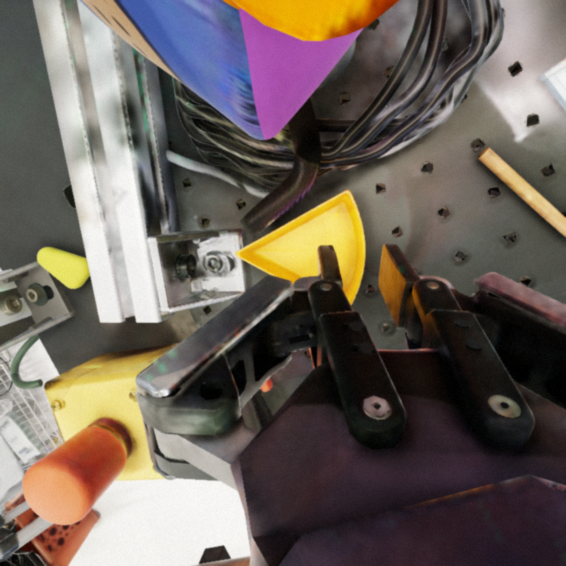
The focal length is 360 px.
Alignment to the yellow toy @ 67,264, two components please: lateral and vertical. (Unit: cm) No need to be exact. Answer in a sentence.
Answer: Pointing the fingers straight at the yellow toy @ 67,264 calls for a shift of 19cm left and 4cm down.
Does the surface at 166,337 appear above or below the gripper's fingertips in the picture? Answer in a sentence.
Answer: The surface at 166,337 appears below the gripper's fingertips in the picture.
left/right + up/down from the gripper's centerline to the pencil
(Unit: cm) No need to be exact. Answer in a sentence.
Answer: Depth aside, aligning with the pencil needs a move of 8cm right and 3cm up.
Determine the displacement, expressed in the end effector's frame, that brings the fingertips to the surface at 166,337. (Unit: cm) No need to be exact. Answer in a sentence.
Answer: The fingertips will meet the surface at 166,337 after a gripper-frame move of 12cm left, 9cm down and 5cm forward.
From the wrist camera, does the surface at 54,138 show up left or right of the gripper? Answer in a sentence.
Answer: To line up with the surface at 54,138, the gripper must shift left.
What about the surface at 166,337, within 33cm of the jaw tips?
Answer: yes
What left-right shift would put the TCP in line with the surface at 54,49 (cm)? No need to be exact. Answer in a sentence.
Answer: The horizontal offset in the image from the tool tip to the surface at 54,49 is 15cm left.
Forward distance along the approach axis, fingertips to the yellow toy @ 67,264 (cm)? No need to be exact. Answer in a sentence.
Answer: The approach-axis offset between the TCP and the yellow toy @ 67,264 is 7cm.
